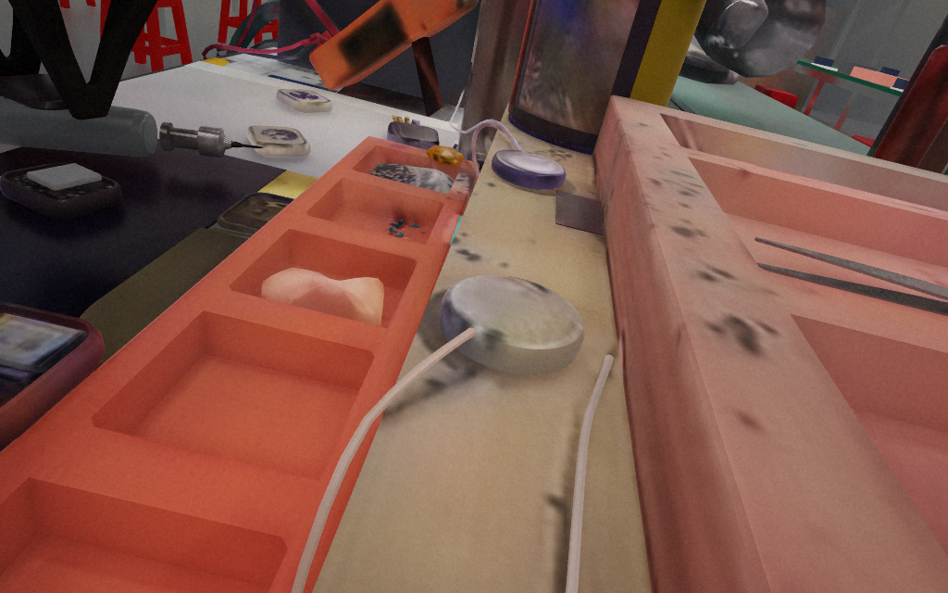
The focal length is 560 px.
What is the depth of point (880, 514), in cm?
6.5
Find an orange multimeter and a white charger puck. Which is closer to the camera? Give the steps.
Orange multimeter: at (392, 25), depth ≈ 53.8 cm
White charger puck: at (532, 318), depth ≈ 13.9 cm
Depths: 13.9 < 53.8
Answer: white charger puck
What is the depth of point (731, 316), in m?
0.102
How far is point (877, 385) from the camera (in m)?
0.112
